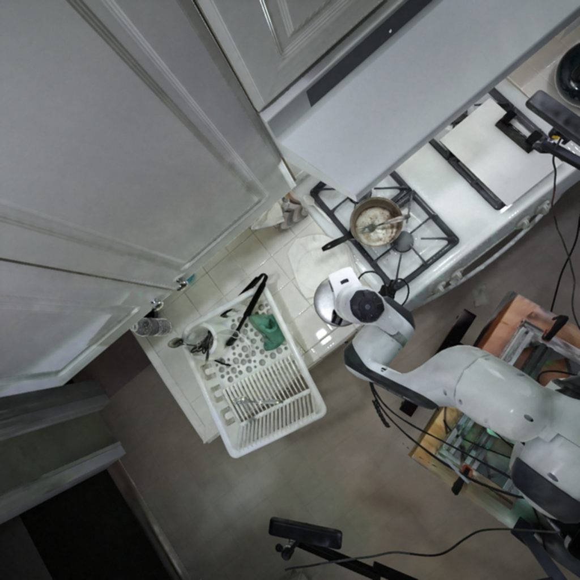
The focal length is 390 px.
Looking at this photo, what's the depth of the pot near [386, 207], in m? Digits only.
1.27
Looking at this photo, what's the depth of the burner grate near [477, 186], in m? Digits only.
1.24
Looking at this photo, what's the depth of the white dish rack near [234, 432], in m? Digits only.
1.28
Looking at this photo, what's the depth of point [437, 285], in m? Digits only.
1.29
Looking at this photo, what's the depth of the oven door handle near [500, 252], in m? Digits only.
1.35
